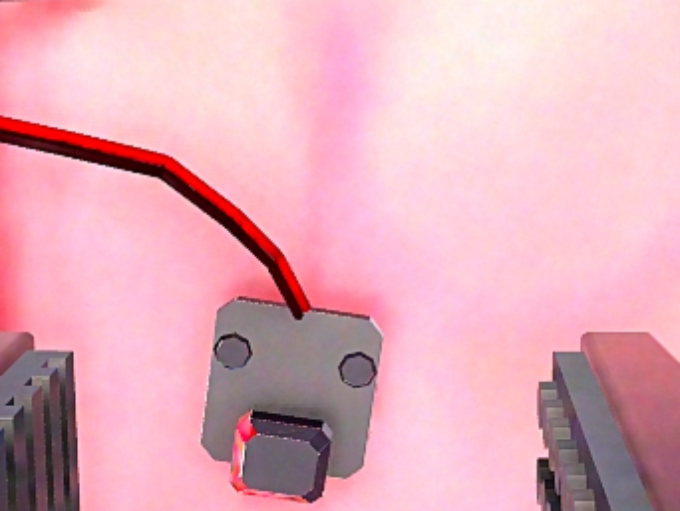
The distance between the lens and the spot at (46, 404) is 92 mm.
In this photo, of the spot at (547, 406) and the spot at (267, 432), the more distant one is the spot at (267, 432).
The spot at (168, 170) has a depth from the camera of 130 mm.
